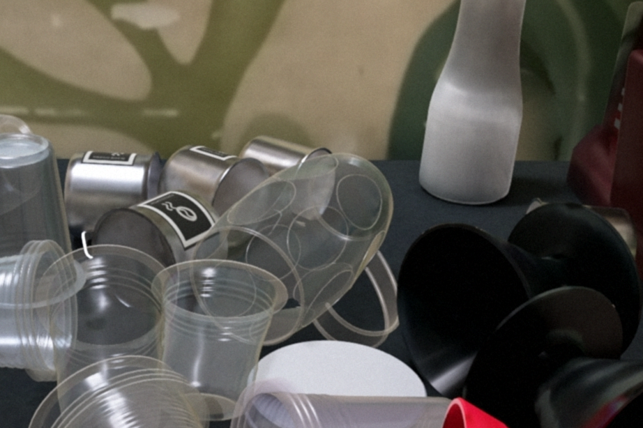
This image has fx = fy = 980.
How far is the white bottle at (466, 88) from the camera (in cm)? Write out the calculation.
True size ≈ 5.9 cm
Endpoints: (436, 84), (522, 96)
Size in the image = √((522 - 436)² + (96 - 84)²) = 87 px
Distance = focal length × true size / size in the image = 980 × 5.9 / 87 = 66.5 cm
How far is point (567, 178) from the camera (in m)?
0.735
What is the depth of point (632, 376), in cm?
35.7
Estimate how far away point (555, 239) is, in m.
0.495
